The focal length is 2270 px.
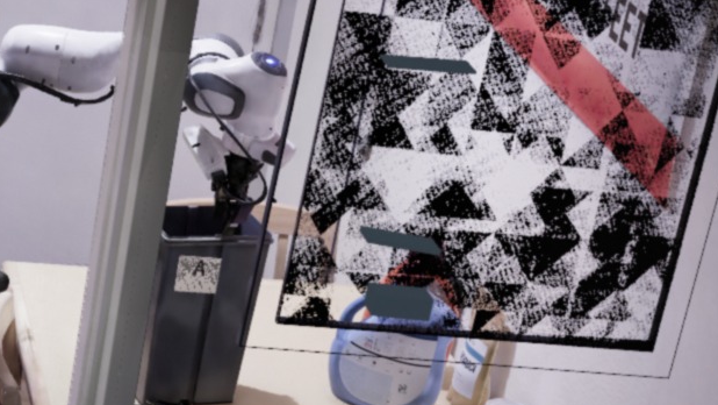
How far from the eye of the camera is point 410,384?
4.352 metres

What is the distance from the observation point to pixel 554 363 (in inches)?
165.05

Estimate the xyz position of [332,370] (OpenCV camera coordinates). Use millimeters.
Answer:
(-51, 326, 4410)

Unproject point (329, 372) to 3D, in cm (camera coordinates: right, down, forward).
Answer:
(-5.8, 33.2, 442.4)

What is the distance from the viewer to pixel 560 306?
3.181 m

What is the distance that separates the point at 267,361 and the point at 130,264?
1780 mm

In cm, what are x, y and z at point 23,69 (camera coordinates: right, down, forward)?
(-57.9, -23.0, 391.9)

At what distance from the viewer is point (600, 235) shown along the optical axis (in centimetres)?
315.1

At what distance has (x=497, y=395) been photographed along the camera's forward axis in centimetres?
446.8

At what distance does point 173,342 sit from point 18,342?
518 mm

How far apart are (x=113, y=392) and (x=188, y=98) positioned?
1187 mm

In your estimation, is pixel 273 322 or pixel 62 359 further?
pixel 273 322

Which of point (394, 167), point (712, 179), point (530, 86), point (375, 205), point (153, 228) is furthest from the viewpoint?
point (394, 167)

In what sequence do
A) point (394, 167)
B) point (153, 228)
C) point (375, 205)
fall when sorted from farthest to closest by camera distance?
point (394, 167)
point (375, 205)
point (153, 228)

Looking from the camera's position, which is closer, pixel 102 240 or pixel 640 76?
pixel 102 240

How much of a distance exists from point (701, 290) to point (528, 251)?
57.7 cm

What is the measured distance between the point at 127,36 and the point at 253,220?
1486mm

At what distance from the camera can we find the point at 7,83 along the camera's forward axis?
12.819 feet

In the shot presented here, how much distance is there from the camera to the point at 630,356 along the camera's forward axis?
3.863 m

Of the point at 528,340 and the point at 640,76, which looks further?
the point at 640,76

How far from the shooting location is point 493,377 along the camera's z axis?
4.501 metres

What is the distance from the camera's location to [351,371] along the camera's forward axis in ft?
14.382

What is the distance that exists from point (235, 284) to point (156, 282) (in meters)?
0.152
